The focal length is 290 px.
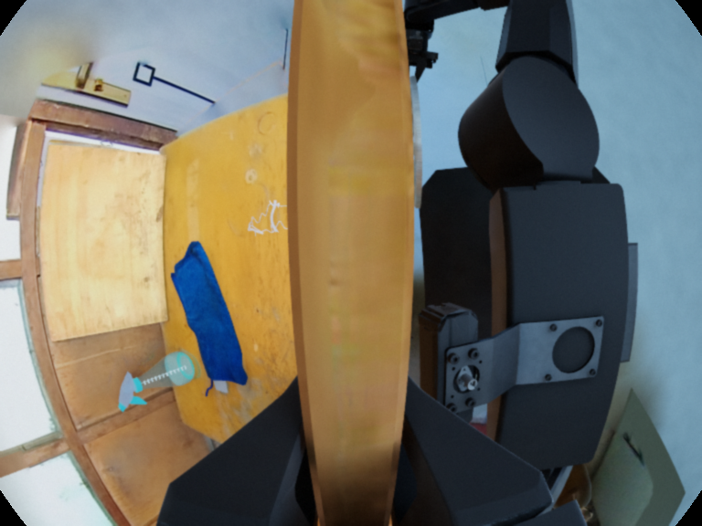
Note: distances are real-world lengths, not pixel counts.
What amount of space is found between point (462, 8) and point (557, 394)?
601mm

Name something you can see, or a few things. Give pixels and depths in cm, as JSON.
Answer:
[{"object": "large wooden board", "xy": [98, 263], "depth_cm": 43.7}, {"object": "clear spray bottle", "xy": [183, 366], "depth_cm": 52.9}, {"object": "blue cloth", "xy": [218, 342], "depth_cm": 51.3}]

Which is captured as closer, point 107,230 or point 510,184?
point 510,184

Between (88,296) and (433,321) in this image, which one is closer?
(433,321)

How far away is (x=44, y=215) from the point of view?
1.061 feet

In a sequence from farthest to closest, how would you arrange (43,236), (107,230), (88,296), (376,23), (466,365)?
1. (107,230)
2. (88,296)
3. (43,236)
4. (466,365)
5. (376,23)

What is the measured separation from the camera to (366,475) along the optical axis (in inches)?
2.03

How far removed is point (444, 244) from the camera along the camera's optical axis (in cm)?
77.5

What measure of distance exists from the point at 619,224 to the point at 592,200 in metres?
0.031

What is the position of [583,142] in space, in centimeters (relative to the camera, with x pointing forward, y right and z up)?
(18.5, 21.1, 11.0)

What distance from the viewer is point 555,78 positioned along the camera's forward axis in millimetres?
182

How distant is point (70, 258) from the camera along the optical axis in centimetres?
38.2

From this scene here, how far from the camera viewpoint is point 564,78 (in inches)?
7.17

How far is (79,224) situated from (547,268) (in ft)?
2.407

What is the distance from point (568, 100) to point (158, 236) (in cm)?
75.5

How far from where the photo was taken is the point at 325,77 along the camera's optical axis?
0.126 feet

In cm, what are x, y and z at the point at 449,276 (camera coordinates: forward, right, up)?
(77.6, 27.6, -3.7)

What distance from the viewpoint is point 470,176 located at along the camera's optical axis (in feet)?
2.406
